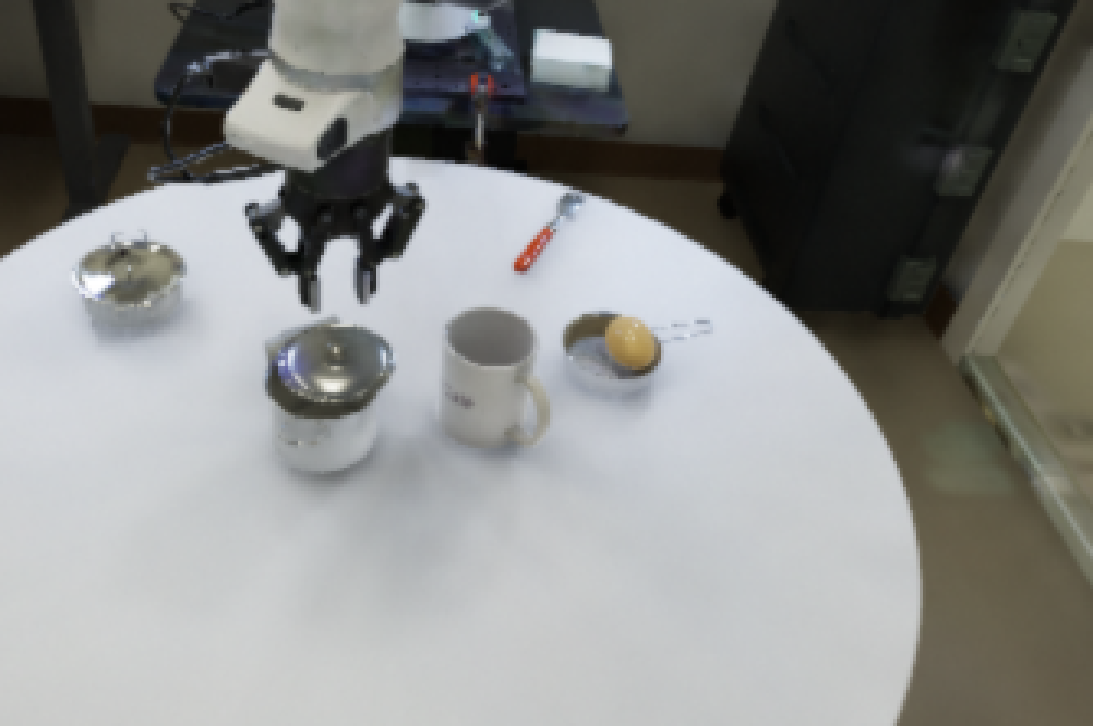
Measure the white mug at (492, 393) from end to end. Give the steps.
Real span: about 12.3 cm
Endpoints: (492, 307), (492, 448)
Span in the image = 448 - 307 = 141 px
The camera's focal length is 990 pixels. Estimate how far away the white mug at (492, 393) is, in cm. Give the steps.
Depth = focal length * real span / span in the image = 990 * 12.3 / 141 = 86.4 cm
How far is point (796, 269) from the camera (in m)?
2.149
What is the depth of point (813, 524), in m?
0.856
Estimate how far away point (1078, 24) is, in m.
1.921
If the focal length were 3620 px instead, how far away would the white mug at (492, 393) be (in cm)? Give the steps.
Depth = focal length * real span / span in the image = 3620 * 12.3 / 141 = 315.8 cm
